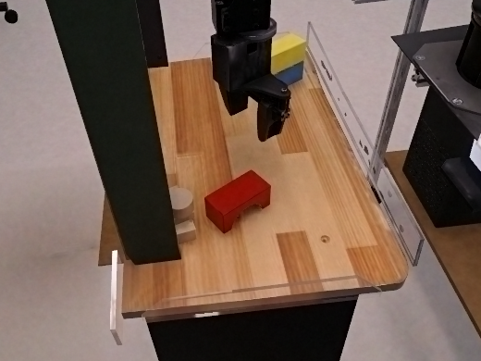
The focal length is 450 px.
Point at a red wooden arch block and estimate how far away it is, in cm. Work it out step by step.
Location: (240, 189)
Edge pixels: (209, 219), (266, 182)
Span in pixels = √((266 − 209)² + (219 − 182)²) = 68 px
True span ≈ 6.7 cm
Distance = focal length × true span ÷ span in pixels = 450 × 6.7 ÷ 68 = 44.3 cm
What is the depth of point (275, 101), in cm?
40.9
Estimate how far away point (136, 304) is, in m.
0.395
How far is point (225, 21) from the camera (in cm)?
36.5
